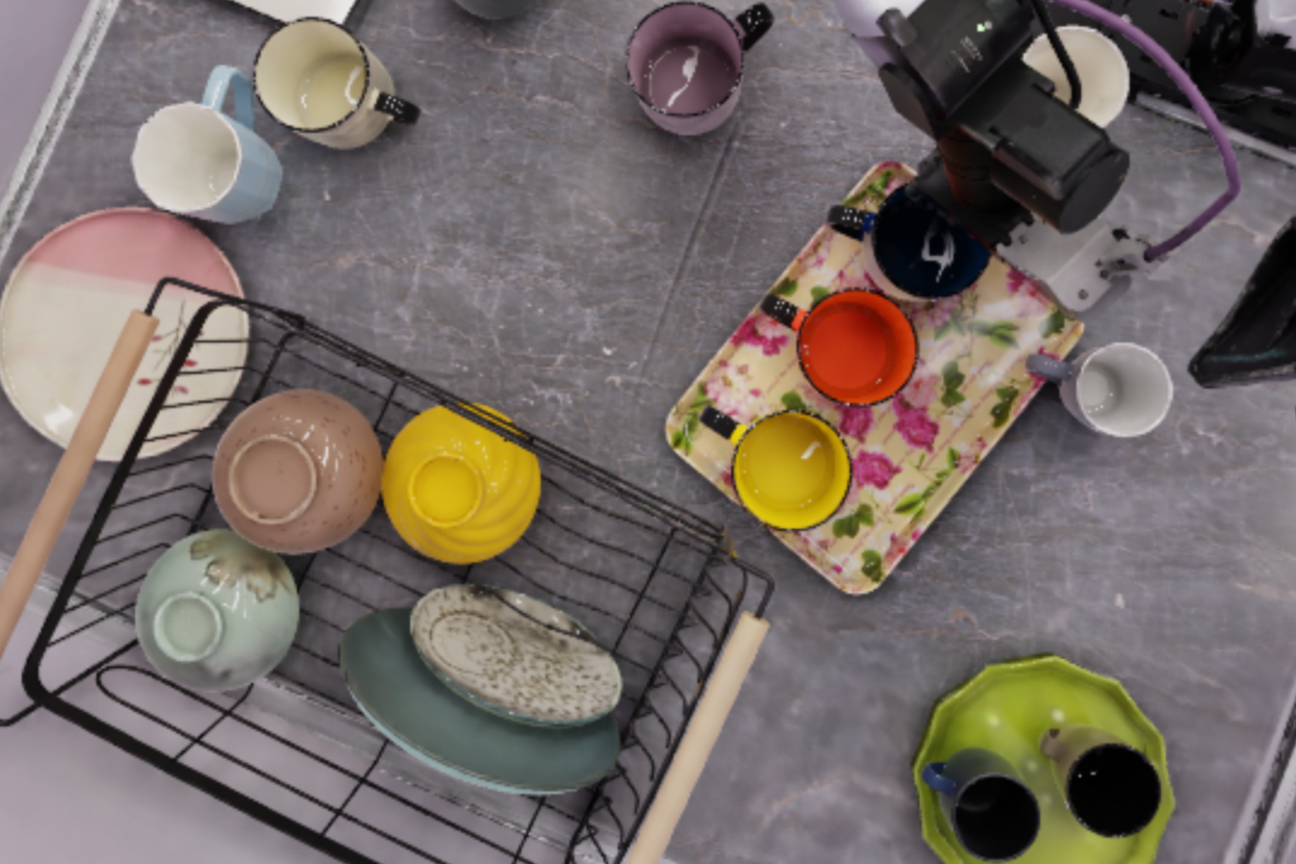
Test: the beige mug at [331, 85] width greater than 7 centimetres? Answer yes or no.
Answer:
yes
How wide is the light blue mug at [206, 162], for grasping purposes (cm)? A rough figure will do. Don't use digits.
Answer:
nine centimetres
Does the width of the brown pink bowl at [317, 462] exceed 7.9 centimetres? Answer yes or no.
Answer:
yes
